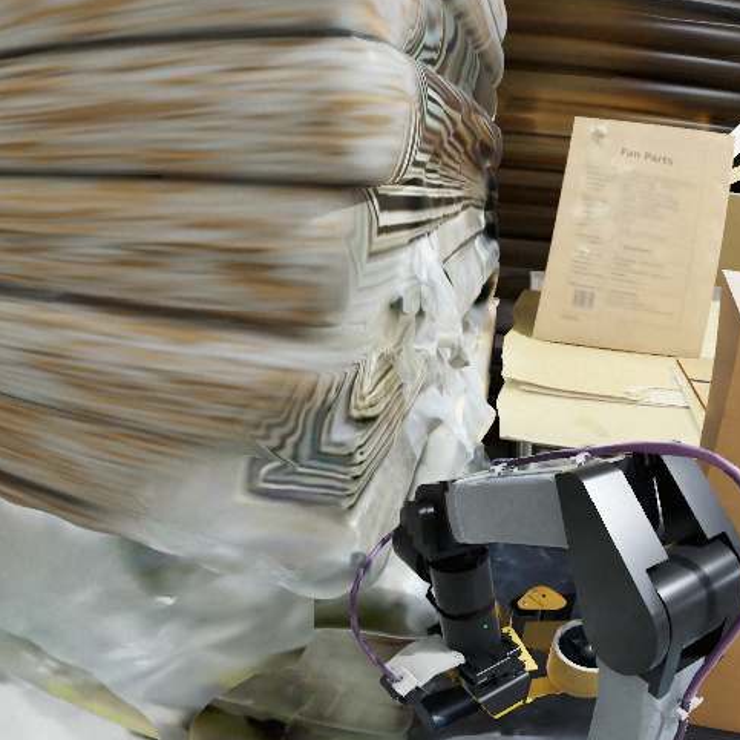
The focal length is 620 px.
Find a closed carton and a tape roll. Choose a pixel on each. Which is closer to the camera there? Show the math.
Closed carton: pixel (648, 233), depth ≈ 132.4 cm
Tape roll: pixel (550, 631), depth ≈ 64.3 cm
Depths: 64.3 < 132.4
Closer: tape roll
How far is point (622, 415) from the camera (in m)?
1.080
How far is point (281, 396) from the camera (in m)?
0.608
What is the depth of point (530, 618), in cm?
64.1
